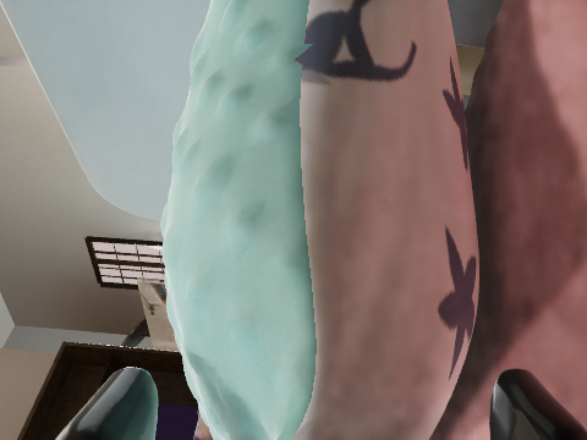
more distant: point (x=148, y=214) or point (x=242, y=135): point (x=148, y=214)
point (x=237, y=9) observed depth (cm): 18.5
estimated depth of point (x=234, y=150) (cm): 15.4
